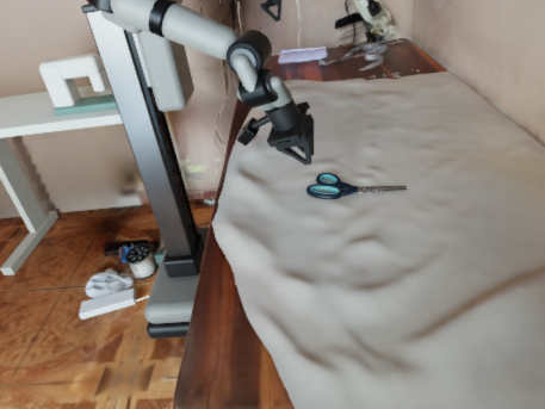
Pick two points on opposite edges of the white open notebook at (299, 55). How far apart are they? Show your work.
Physical span ≈ 20.5 cm
Endpoints: (279, 57), (326, 53)
Span in the image = √((326 - 279)² + (57 - 53)²) = 47 px
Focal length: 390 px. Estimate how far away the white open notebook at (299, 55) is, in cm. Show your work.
Distance from the camera = focal length × physical span / span in the image = 390 × 20.5 / 47 = 170.1 cm
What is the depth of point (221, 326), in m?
0.600
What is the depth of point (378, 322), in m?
0.563
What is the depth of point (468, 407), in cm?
45.2
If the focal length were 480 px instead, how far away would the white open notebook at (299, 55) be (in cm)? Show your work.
Distance from the camera = focal length × physical span / span in the image = 480 × 20.5 / 47 = 209.4 cm
